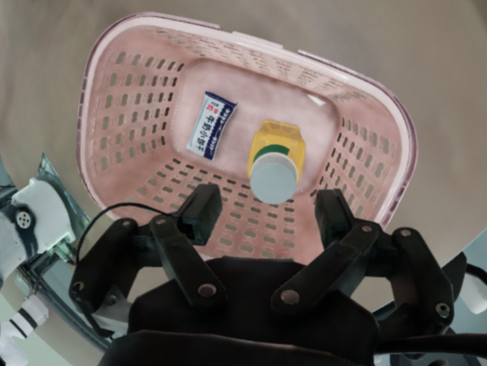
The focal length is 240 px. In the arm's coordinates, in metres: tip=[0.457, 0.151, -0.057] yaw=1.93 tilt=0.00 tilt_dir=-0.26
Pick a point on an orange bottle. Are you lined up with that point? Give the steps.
Orange bottle: pixel (274, 142)
Spot straight below the gripper: (270, 184)
Offset right in the picture ~ 0.002 m
Offset up in the picture ~ 0.024 m
Picture right, in the arm's axes = (cos(yaw), sin(yaw)) = (cos(1.93), sin(1.93)) = (-0.352, 0.936)
Picture up, in the arm's axes = (-sin(yaw), cos(yaw)) = (-0.936, -0.352)
Move = offset right * picture right + offset up * picture up = 0.002 * (-0.352, 0.936) + 0.024 * (-0.936, -0.352) = (-0.023, -0.007) m
New position = tip + move = (0.457, 0.151) + (-0.023, -0.007) = (0.434, 0.144) m
Length of the move = sqrt((-0.023)**2 + (-0.007)**2) = 0.024 m
Lined up (within 0.02 m)? 0.024 >= 0.02, so no
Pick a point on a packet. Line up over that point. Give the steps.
Packet: pixel (218, 115)
Spot straight below the gripper: (270, 184)
Offset right in the picture ~ -0.079 m
Offset up in the picture ~ 0.040 m
Picture right, in the arm's axes = (cos(yaw), sin(yaw)) = (cos(1.93), sin(1.93)) = (-0.352, 0.936)
Picture up, in the arm's axes = (-sin(yaw), cos(yaw)) = (-0.936, -0.352)
Move = offset right * picture right + offset up * picture up = -0.079 * (-0.352, 0.936) + 0.040 * (-0.936, -0.352) = (-0.010, -0.088) m
New position = tip + move = (0.457, 0.151) + (-0.010, -0.088) = (0.447, 0.063) m
Length of the move = sqrt((-0.010)**2 + (-0.088)**2) = 0.089 m
Lined up already (within 0.02 m)? 0.089 >= 0.02, so no
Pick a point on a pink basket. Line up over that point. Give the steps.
Pink basket: pixel (273, 93)
Spot straight below the gripper: (270, 184)
Offset right in the picture ~ -0.005 m
Offset up in the picture ~ 0.068 m
Picture right, in the arm's axes = (cos(yaw), sin(yaw)) = (cos(1.93), sin(1.93)) = (-0.352, 0.936)
Picture up, in the arm's axes = (-sin(yaw), cos(yaw)) = (-0.936, -0.352)
Move = offset right * picture right + offset up * picture up = -0.005 * (-0.352, 0.936) + 0.068 * (-0.936, -0.352) = (-0.062, -0.029) m
New position = tip + move = (0.457, 0.151) + (-0.062, -0.029) = (0.395, 0.122) m
Length of the move = sqrt((-0.062)**2 + (-0.029)**2) = 0.068 m
Lined up already (within 0.02 m)? 0.068 >= 0.02, so no
